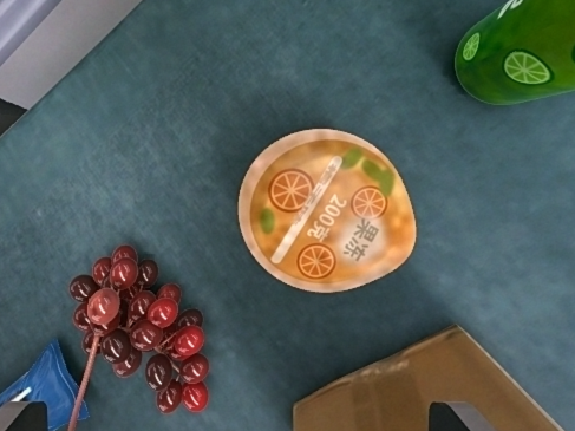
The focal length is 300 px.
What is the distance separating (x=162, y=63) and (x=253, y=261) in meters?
0.168

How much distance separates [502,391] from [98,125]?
0.984 feet

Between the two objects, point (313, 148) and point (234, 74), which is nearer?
point (313, 148)

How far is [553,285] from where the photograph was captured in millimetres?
231

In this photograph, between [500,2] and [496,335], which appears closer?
[500,2]

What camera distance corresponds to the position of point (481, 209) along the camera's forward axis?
221mm

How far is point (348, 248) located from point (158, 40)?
7.85 inches

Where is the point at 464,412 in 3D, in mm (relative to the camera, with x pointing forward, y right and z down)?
(76, 34, 38)

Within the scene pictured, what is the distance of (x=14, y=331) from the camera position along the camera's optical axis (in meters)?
0.252

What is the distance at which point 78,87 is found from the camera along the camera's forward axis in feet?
0.665

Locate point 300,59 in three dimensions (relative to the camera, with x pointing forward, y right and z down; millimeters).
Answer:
(198, 7, -113)

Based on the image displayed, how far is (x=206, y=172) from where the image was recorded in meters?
0.217

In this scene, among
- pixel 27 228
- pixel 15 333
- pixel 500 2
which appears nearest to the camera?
pixel 500 2

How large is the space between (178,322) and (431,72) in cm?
25.0

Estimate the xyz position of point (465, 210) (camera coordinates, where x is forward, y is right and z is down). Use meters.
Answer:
(0.221, 0.112, -0.009)

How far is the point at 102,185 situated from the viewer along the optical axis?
0.724 feet

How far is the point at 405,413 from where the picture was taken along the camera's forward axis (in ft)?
0.651

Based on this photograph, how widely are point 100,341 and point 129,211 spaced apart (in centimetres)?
9.1

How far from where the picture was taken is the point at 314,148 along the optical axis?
6.37 inches

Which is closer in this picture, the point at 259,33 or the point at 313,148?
the point at 313,148

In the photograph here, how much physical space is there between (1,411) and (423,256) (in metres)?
0.224

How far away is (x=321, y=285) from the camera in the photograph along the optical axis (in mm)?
180

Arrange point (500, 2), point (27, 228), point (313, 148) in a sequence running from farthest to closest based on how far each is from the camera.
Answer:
point (27, 228)
point (500, 2)
point (313, 148)
